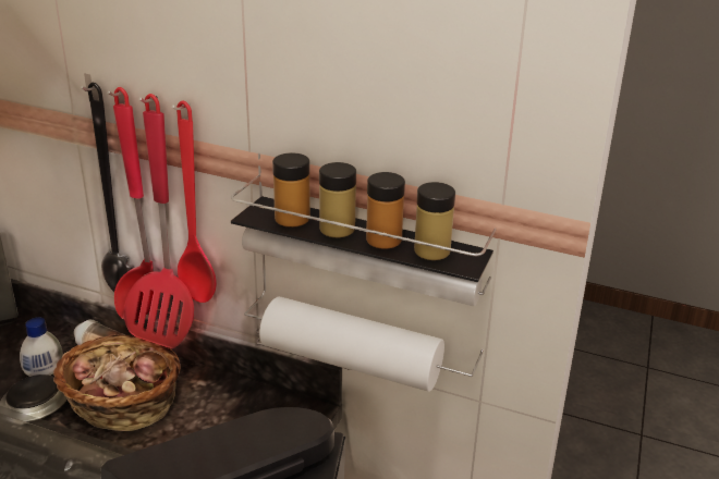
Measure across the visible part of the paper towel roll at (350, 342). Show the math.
Physical size ≈ 6.3 cm
Edge pixels: (344, 367), (358, 317)
Size in the image = √((358 − 344)² + (367 − 317)²) = 52 px
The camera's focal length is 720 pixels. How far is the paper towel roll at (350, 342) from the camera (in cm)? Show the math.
Depth = focal length × physical size ÷ size in the image = 720 × 6.3 ÷ 52 = 87.2 cm
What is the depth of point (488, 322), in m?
0.882
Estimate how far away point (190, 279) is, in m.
1.005
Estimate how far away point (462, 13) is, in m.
0.744
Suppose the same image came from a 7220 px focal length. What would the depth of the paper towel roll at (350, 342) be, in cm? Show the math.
Depth = focal length × physical size ÷ size in the image = 7220 × 6.3 ÷ 52 = 874.7 cm
